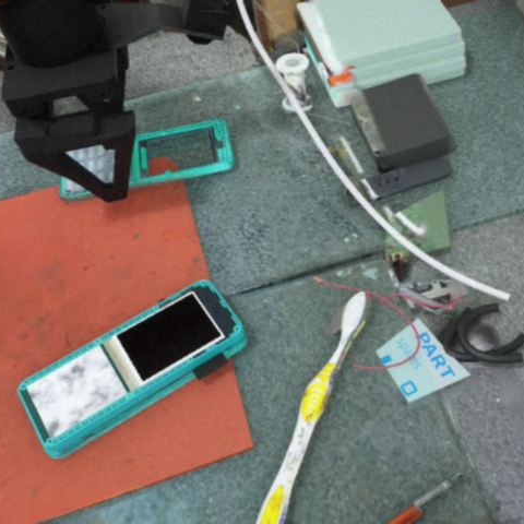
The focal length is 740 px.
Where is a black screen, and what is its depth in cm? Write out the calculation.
Location: (180, 336)
Endpoints: (126, 361), (208, 313)
Size in the image = sqrt((208 - 126)**2 + (361 - 313)**2) = 95 px
Actual size ~ 5.3 cm
Depth = focal length * actual size / size in the image = 740 * 5.3 / 95 = 41.3 cm
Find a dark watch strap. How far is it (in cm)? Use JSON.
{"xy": [418, 178], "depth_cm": 51.4}
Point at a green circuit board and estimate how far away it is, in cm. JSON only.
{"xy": [418, 222], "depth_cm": 49.2}
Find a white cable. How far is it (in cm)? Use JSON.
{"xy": [290, 97], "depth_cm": 52.8}
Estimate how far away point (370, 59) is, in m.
0.554
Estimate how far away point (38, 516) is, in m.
0.386
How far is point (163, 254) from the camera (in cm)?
48.9
